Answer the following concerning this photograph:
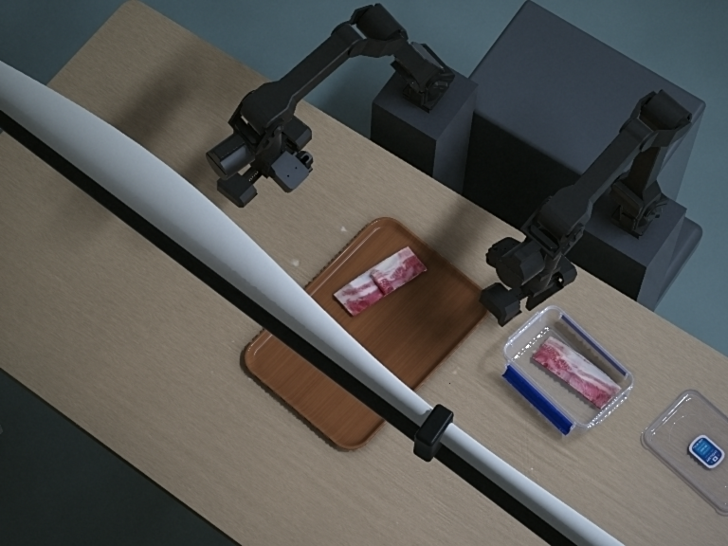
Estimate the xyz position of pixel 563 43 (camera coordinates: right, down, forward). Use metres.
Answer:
(0.376, -0.433, 4.635)

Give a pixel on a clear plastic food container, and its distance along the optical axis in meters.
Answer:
(562, 402), 4.236 meters

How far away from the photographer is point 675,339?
14.084ft

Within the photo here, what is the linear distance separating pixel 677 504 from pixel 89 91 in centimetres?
129.1

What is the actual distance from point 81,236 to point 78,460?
758 mm

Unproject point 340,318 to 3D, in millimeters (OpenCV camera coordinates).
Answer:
(-40, 78, 4290)

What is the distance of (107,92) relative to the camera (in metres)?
4.47

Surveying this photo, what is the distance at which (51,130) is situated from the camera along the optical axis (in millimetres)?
2900

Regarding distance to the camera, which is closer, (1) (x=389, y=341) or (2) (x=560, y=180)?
(1) (x=389, y=341)

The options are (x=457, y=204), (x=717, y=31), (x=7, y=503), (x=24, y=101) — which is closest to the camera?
(x=24, y=101)

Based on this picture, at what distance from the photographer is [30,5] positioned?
17.680 ft

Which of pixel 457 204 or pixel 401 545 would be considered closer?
pixel 401 545

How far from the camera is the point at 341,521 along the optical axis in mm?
4141

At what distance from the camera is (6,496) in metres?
4.92

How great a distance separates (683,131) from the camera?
4.03 m

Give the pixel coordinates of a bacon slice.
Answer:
(585, 377)

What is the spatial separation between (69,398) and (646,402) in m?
0.99

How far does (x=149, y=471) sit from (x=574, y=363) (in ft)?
2.48

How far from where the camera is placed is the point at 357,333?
4279mm
